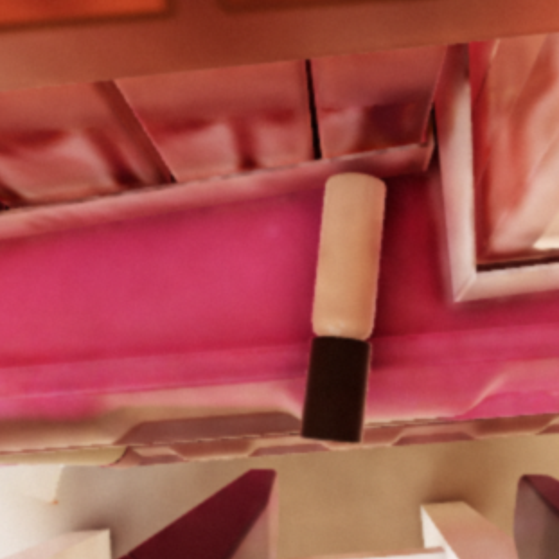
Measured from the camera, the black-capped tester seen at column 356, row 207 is 6.7 in away.
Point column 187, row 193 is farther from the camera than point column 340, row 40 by 3.6 in.
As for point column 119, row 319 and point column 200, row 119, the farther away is point column 119, row 319.
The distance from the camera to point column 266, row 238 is 7.4 in.
